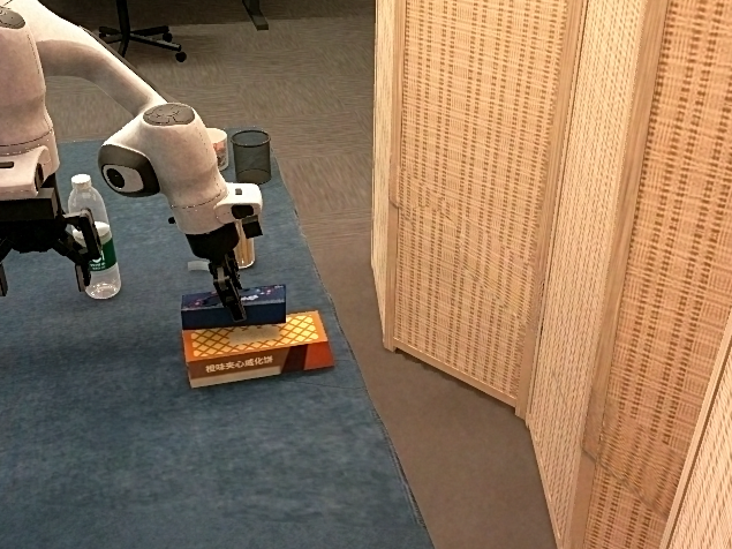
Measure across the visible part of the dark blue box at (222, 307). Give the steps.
Physical size ≈ 16.2 cm
Edge pixels: (181, 311), (285, 303)
Size in the image = √((285 − 181)² + (311 − 303)²) = 104 px
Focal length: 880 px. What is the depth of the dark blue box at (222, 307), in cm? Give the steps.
Distance from the camera = focal length × physical size / size in the image = 880 × 16.2 / 104 = 137.1 cm
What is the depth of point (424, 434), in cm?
241.1
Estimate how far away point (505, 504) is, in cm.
220.4
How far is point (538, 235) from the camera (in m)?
2.163
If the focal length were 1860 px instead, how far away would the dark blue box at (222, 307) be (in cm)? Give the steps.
Distance from the camera = focal length × physical size / size in the image = 1860 × 16.2 / 104 = 289.7 cm
